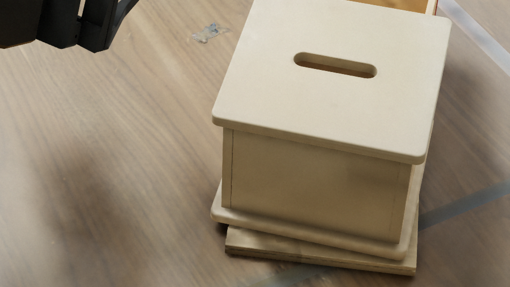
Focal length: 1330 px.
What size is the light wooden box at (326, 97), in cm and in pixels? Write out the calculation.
Actual span ≈ 18.4 cm
Edge pixels: (297, 239), (346, 0)
Span in the image = √((346 − 297)² + (239 − 0)²) = 244 px
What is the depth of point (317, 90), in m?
0.938
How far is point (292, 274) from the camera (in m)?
0.972
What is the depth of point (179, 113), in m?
1.098
